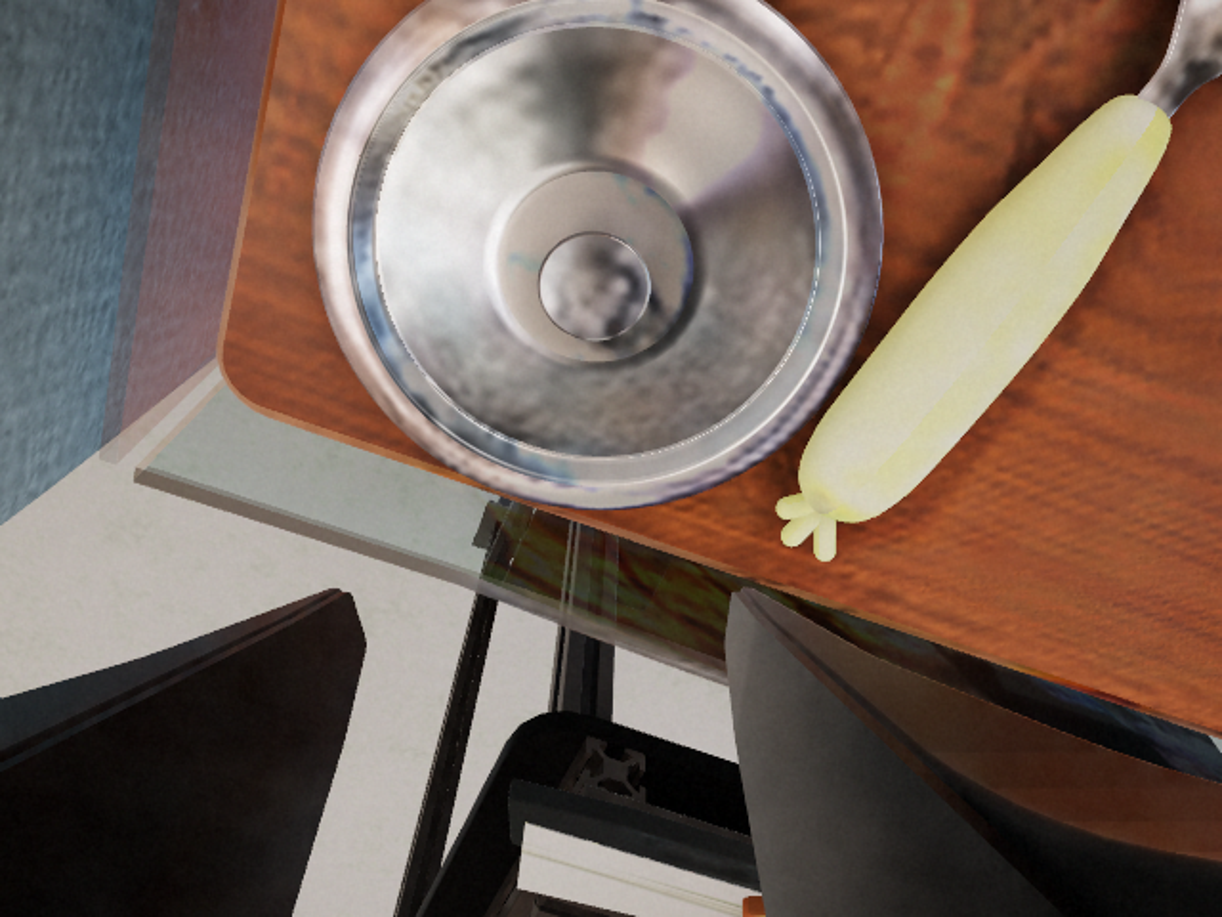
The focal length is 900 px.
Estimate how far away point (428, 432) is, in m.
0.178
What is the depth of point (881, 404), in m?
0.160
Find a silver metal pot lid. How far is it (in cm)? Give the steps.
Pixel: (581, 270)
Opposite edges: (313, 255), (881, 255)
Span in the image = 881 - 313 = 568 px
True span ~ 10.1 cm
Distance = focal length * true span / span in the image = 900 * 10.1 / 568 = 16.0 cm
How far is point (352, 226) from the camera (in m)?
0.159
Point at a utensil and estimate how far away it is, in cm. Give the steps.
Pixel: (1085, 199)
Opposite edges: (964, 239), (1059, 319)
Span in the image = sqrt((1059 - 964)**2 + (319 - 239)**2) = 124 px
True span ~ 2.1 cm
Distance = focal length * true span / span in the image = 900 * 2.1 / 124 = 15.2 cm
